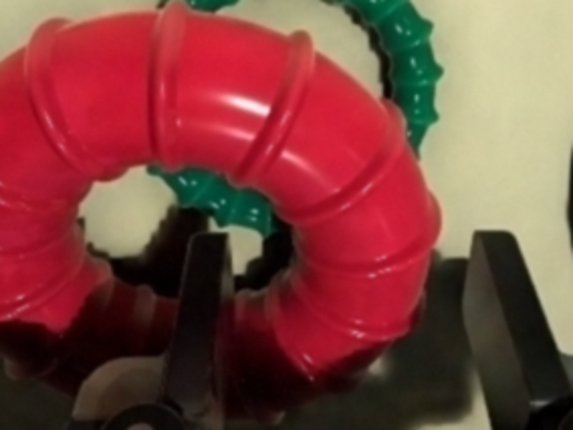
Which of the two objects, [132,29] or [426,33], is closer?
[132,29]

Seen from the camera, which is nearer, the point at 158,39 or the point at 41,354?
the point at 158,39

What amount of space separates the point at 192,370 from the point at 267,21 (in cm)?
7.0

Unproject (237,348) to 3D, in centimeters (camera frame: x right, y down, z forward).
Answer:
(-1.0, 2.6, 14.3)

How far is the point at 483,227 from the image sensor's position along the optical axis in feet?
0.55

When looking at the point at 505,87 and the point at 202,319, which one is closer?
the point at 202,319

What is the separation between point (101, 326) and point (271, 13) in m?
0.07

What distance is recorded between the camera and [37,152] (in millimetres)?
107

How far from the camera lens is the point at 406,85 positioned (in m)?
0.14

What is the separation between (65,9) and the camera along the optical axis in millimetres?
131

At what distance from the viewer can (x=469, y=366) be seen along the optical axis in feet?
0.63

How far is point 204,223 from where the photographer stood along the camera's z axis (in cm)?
15.9

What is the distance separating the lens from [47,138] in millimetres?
105

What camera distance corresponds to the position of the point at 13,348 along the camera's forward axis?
136 millimetres

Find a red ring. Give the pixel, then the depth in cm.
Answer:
(321, 124), 10.6 cm

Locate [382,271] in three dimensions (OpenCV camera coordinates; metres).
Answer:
(0.016, 0.009, 0.119)

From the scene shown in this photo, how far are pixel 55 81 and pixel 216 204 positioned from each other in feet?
0.16

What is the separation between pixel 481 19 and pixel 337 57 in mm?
31
